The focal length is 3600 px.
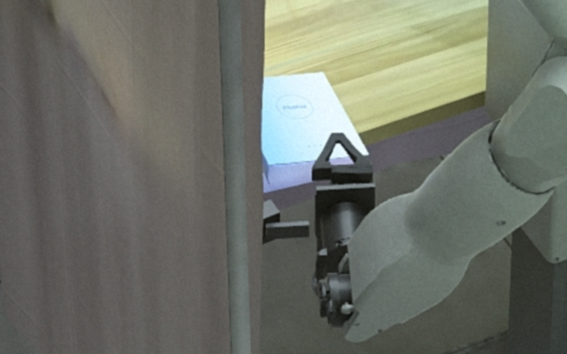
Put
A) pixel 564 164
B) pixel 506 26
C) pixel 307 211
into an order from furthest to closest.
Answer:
pixel 307 211
pixel 506 26
pixel 564 164

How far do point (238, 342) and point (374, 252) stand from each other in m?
0.20

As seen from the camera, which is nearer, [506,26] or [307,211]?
[506,26]

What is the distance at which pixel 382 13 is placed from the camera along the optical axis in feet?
14.26

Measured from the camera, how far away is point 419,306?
386.2cm

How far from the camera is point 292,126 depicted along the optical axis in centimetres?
414.6

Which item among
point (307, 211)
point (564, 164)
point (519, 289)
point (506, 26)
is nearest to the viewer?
point (564, 164)

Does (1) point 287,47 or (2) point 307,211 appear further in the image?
(2) point 307,211

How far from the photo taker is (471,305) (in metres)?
5.03

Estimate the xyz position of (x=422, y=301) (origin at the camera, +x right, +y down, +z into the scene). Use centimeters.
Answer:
(14.9, 13.4, 385.4)

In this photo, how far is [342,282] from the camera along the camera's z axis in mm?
3910

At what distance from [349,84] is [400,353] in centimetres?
79.6

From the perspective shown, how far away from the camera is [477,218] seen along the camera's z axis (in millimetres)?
3718

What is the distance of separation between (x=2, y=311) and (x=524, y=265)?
0.99m

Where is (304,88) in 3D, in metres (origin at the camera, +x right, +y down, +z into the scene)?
(0.024, -0.103, 4.202)

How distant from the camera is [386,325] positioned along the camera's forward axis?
12.765 feet

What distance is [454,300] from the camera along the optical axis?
5035 millimetres

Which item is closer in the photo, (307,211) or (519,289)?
(519,289)

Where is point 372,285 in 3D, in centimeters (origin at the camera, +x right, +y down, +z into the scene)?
(9.4, 11.5, 382.4)

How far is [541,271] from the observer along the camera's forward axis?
4.27 meters

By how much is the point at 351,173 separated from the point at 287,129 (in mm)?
172

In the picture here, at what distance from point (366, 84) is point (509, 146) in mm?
626
